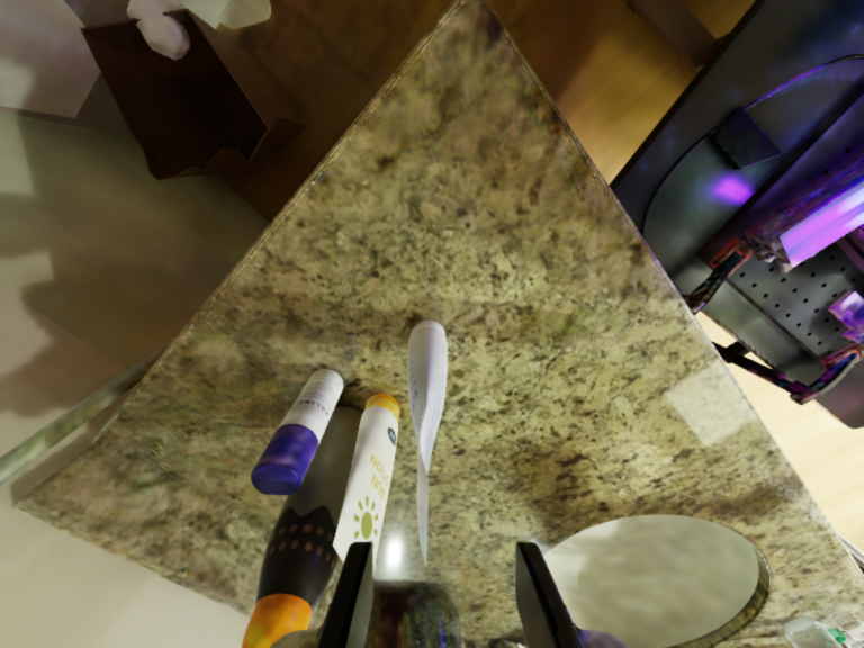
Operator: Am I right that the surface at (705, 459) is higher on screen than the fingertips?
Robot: yes
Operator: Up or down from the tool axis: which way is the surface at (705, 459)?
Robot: down
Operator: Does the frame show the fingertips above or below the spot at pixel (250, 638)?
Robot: above
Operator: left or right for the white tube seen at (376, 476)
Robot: left
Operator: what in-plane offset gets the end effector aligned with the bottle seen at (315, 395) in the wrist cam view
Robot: left: 4.2 inches, up: 0.4 inches
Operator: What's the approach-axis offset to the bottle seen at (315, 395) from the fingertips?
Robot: 6.7 inches
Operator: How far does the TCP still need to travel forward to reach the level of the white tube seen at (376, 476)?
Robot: 5.3 inches
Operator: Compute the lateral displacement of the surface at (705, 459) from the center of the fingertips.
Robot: right: 12.8 inches
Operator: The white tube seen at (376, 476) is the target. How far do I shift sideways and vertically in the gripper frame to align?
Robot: left: 1.9 inches, down: 1.7 inches
